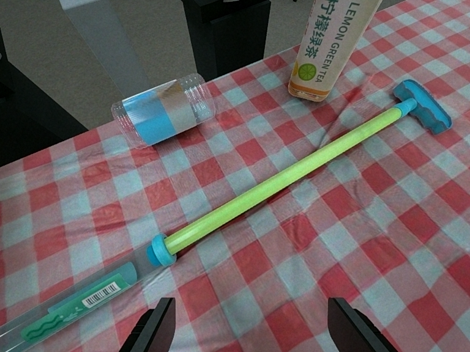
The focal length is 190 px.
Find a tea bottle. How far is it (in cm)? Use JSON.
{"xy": [330, 51], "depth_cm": 21.4}
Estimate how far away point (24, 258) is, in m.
0.201
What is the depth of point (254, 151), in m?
0.251
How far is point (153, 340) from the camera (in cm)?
7.7
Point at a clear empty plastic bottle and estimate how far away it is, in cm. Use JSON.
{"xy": [149, 126], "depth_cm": 21.3}
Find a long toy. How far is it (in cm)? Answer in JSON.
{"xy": [89, 300], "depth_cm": 16.2}
